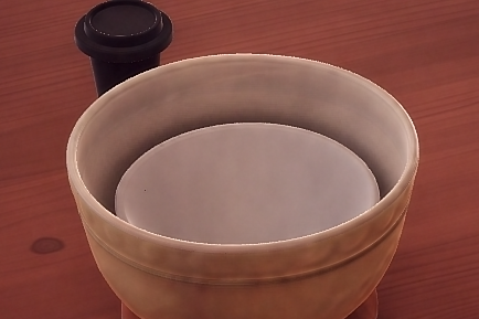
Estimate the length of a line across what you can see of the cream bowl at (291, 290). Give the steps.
Physical size: about 10.6 cm
Opposite edges: (76, 202), (409, 202)
Apparent size = 409 - 76 = 333 px
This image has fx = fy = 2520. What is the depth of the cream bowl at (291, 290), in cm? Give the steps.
Depth = focal length * physical size / apparent size = 2520 * 10.6 / 333 = 80.2 cm
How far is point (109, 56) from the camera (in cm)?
93.2
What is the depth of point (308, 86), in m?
0.870
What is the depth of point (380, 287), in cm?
87.6
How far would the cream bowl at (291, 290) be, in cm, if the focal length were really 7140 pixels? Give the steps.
Depth = focal length * physical size / apparent size = 7140 * 10.6 / 333 = 227.3 cm
